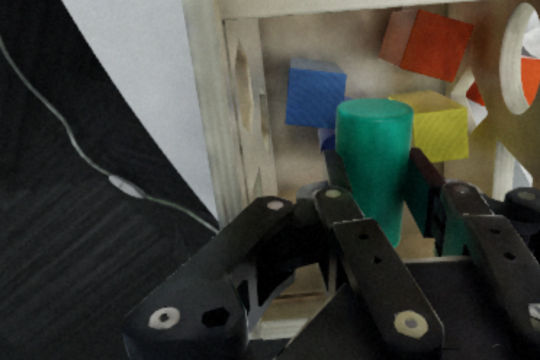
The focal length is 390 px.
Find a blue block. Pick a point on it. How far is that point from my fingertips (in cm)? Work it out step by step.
Where the fingertips would meet: pixel (370, 169), depth ~ 17.2 cm
Blue block: pixel (309, 87), depth ~ 19.8 cm
Forward = object depth - fingertip depth = 19.8 - 17.2 = 2.6 cm
Right of the fingertips ~ -2.6 cm
Down from the fingertips ~ -4.0 cm
Straight-line distance = sqrt(forward**2 + right**2 + down**2) = sqrt(2.6**2 + (-2.6)**2 + (-4.0)**2) = 5.4 cm
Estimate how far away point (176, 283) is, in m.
0.087
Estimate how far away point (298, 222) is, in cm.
11.9
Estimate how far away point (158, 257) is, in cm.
110.4
